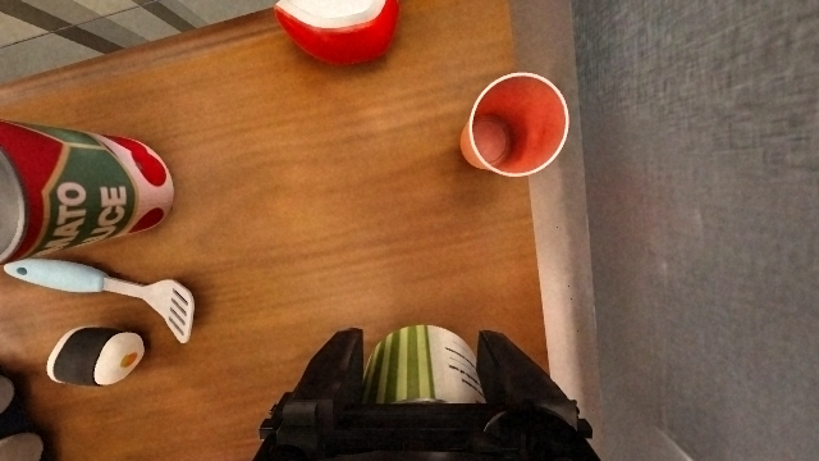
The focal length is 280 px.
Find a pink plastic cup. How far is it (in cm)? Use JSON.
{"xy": [502, 132], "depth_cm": 17.3}
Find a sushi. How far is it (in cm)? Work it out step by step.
Position in the image: (109, 350)
Endpoints: (95, 326), (95, 386)
Span in pixels = 386 − 326 = 60 px
Physical span ≈ 3.5 cm
Distance from the camera = focal length × physical span / span in pixels = 280 × 3.5 / 60 = 16.3 cm
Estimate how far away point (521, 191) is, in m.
0.181
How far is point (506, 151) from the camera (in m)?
0.175
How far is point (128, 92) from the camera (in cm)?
17.2
